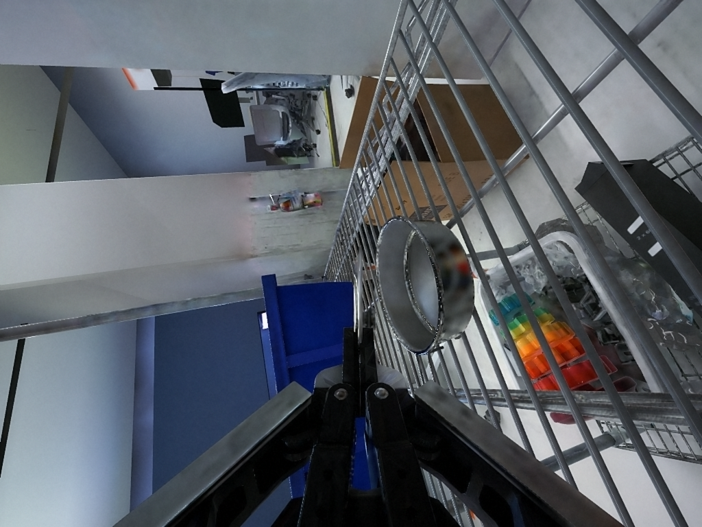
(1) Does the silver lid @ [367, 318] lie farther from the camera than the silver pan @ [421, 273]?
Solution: No
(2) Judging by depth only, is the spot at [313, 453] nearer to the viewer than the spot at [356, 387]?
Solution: Yes
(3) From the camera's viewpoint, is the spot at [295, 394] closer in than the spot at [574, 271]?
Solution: Yes
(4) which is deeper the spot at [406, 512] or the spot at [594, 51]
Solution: spot at [594, 51]
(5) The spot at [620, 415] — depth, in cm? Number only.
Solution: 10.4
